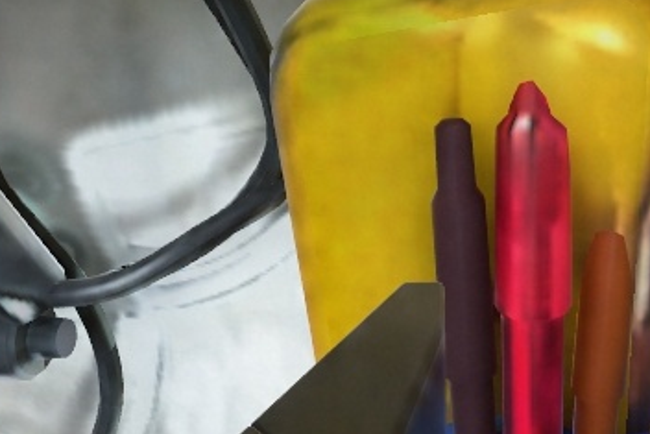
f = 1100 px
[INFO] alignment offset from the gripper axis to the orange pen seen at [606, 388]: Right by 0.013 m / down by 0.037 m.
[INFO] end effector tip to the dark purple pen seen at [479, 359] distance: 0.052 m.
[INFO] axial distance tip to the red pen seen at [541, 296]: 0.041 m.
[INFO] gripper tip distance to point [519, 399]: 0.054 m.
[INFO] the orange pen seen at [606, 388] along-axis offset from fingertips: 0.045 m.
